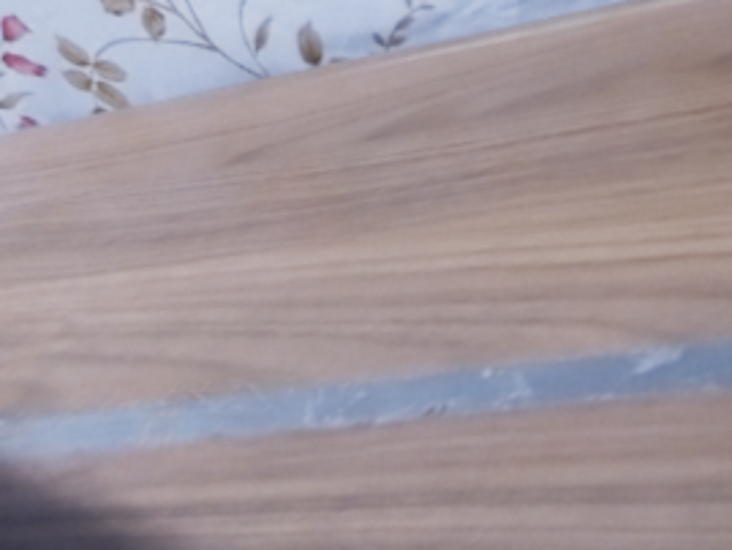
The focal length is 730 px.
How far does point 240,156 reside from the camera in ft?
1.364

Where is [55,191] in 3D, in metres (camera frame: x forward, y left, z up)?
(0.466, 0.166, 0.042)

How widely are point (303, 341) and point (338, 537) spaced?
0.293 feet

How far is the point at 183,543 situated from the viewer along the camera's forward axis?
0.766ft

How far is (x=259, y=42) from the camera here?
19.01 inches

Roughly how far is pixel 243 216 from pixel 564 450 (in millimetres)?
215

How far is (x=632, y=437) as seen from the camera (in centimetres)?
19.4

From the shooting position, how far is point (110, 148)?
485 millimetres

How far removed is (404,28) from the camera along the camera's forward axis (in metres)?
0.457

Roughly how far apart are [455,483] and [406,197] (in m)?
0.153

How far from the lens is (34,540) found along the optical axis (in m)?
0.261

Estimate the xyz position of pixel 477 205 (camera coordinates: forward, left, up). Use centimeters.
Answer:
(30.5, -5.0, 2.7)

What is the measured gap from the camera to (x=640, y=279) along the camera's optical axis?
0.238 metres

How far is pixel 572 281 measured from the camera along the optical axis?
25.0 centimetres

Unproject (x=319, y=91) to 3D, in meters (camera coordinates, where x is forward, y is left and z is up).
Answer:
(0.441, 0.018, 0.100)
